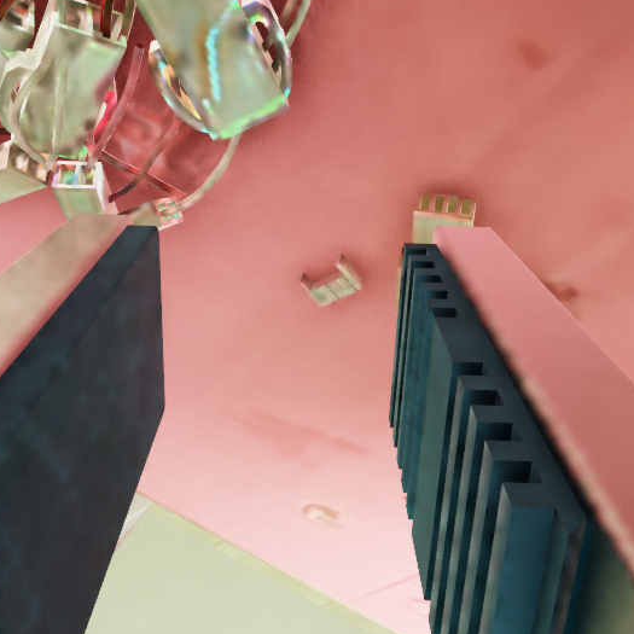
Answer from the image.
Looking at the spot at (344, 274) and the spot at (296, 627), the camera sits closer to the spot at (344, 274).
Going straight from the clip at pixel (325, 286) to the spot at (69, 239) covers 8.5 centimeters.
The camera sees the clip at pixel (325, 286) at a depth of 15.1 centimeters.
